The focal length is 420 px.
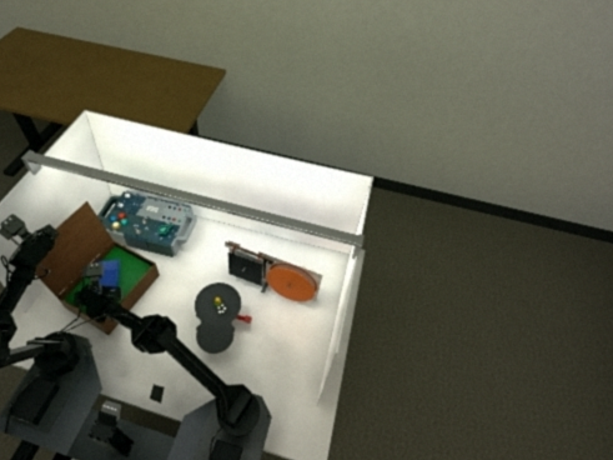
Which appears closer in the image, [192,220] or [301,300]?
[301,300]

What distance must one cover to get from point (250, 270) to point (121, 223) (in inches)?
22.75

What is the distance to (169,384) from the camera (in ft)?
4.609

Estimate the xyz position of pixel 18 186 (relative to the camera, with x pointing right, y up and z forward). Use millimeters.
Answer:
(-916, 136, 1260)

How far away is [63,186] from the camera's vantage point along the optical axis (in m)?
1.487

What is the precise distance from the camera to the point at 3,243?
1.266m

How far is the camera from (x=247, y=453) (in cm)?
122.1

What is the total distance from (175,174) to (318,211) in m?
0.595

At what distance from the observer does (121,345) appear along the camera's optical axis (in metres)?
1.460

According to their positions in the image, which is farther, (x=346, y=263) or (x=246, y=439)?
(x=346, y=263)

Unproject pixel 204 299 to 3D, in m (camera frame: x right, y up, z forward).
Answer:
(-0.367, -0.247, 1.489)

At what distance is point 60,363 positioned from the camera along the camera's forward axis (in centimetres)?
122.6

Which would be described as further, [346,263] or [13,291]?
[346,263]

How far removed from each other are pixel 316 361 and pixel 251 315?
0.947 feet

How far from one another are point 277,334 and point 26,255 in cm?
85.9

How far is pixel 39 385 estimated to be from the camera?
3.988ft

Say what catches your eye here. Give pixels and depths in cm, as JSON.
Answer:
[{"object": "square plate", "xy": [235, 263], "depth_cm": 156.5}, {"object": "control box", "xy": [150, 235], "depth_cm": 164.4}, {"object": "round plate", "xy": [286, 276], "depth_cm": 152.1}, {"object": "figure-eight board", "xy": [222, 329], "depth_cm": 143.7}]

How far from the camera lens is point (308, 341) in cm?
154.7
